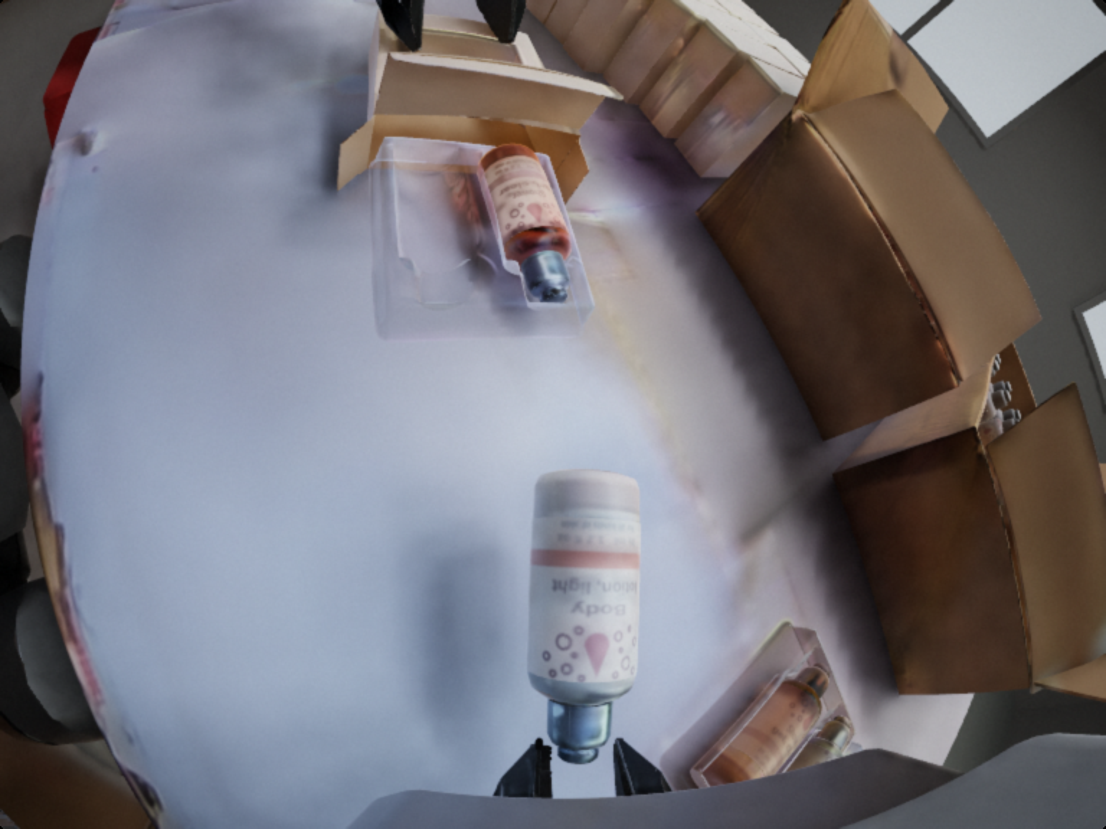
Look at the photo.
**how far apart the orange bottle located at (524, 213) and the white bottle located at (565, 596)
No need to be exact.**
approximately 5 inches

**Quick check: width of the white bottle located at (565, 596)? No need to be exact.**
approximately 1 inch

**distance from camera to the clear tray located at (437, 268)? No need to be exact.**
approximately 7 inches

